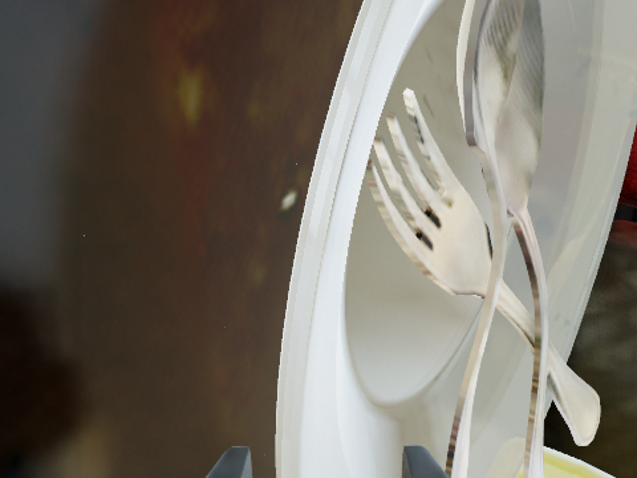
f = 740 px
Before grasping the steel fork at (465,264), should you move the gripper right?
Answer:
yes
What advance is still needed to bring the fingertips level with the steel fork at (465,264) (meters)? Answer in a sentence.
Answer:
The approach depth from the fingertips to the steel fork at (465,264) is about 0.084 meters.
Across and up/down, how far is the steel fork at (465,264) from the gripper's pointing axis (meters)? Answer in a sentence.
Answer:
The sideways and vertical offset from the gripper's axis to the steel fork at (465,264) is 0.036 meters right and 0.012 meters down.
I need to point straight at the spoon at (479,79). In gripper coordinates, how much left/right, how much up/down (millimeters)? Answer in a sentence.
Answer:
Aligning the claw with the spoon at (479,79) in the tool frame takes 34 millimeters right and 37 millimeters up.
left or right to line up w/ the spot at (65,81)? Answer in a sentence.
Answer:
Relative to the gripper, the spot at (65,81) is on the left.
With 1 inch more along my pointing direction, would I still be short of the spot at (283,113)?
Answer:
yes
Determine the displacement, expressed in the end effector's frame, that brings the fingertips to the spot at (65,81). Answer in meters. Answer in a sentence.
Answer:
Using the gripper's own axes, the move from the fingertips to the spot at (65,81) is 0.031 meters left, 0.058 meters up and 0.005 meters forward.
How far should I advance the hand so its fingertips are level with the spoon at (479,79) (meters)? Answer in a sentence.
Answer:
The along-axis distance from the fingertips to the spoon at (479,79) works out to 0.081 meters.
